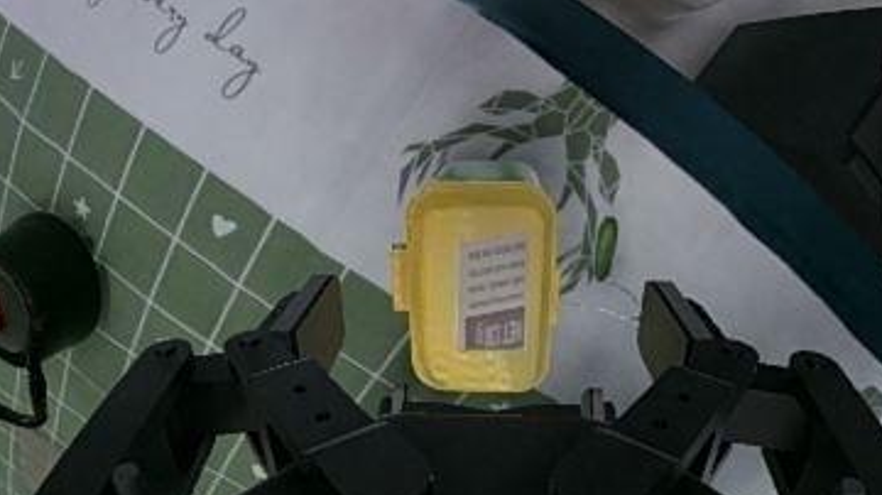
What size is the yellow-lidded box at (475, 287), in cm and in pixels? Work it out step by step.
Physical span ≈ 9.8 cm
Opposite edges: (475, 162), (475, 392)
Span in pixels = 392 - 162 = 230 px
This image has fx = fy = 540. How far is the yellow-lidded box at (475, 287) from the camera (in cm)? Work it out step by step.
Distance = focal length * physical span / span in pixels = 540 * 9.8 / 230 = 23.0 cm
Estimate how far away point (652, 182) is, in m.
0.258
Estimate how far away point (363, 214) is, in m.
0.272
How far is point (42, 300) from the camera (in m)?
0.241
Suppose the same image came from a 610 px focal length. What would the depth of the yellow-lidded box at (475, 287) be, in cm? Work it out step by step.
Distance = focal length * physical span / span in pixels = 610 * 9.8 / 230 = 26.0 cm
